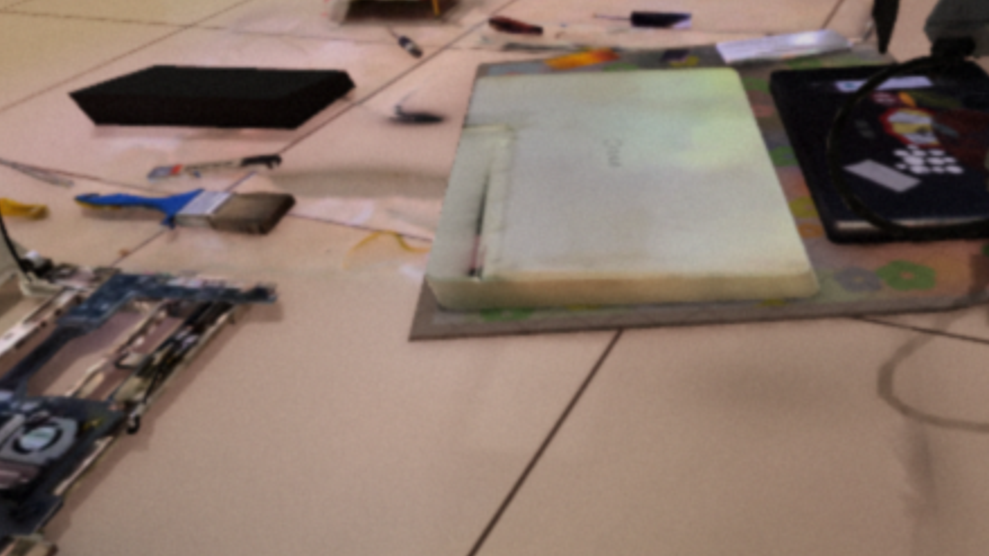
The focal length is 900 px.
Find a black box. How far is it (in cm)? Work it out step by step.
Position in the image: (246, 95)
Edges: (68, 93), (337, 100)
Apparent size = √((337 - 68)² + (100 - 93)²) = 269 px
Actual size ≈ 26.7 cm
Depth = focal length · actual size / apparent size = 900 · 26.7 / 269 = 89.3 cm
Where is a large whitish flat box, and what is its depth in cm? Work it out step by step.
Position in the image: (577, 158)
Edges: (446, 193), (779, 181)
Apparent size = √((779 - 446)² + (193 - 181)²) = 333 px
Actual size ≈ 24.8 cm
Depth = focal length · actual size / apparent size = 900 · 24.8 / 333 = 67.0 cm
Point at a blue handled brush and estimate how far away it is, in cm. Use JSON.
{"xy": [239, 214], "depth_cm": 73.2}
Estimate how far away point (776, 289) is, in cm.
57.5
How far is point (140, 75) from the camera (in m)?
0.97
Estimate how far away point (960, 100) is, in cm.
76.4
